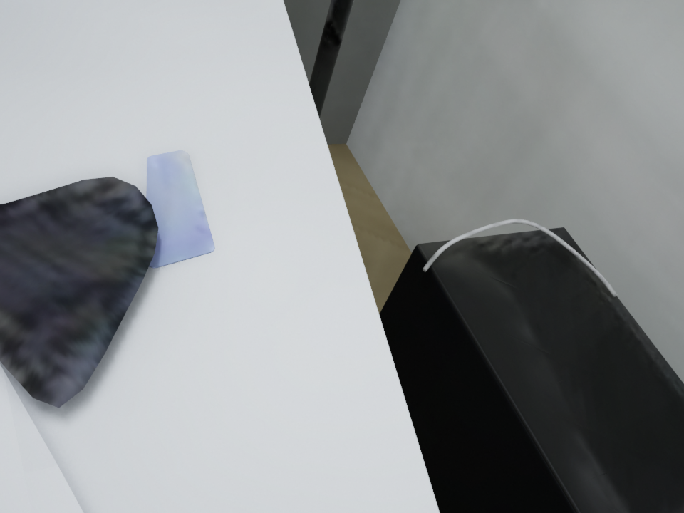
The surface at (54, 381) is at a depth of 28.2 centimeters.
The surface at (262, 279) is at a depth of 36.5 centimeters.
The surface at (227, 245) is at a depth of 37.4 centimeters.
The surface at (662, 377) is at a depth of 75.4 centimeters.
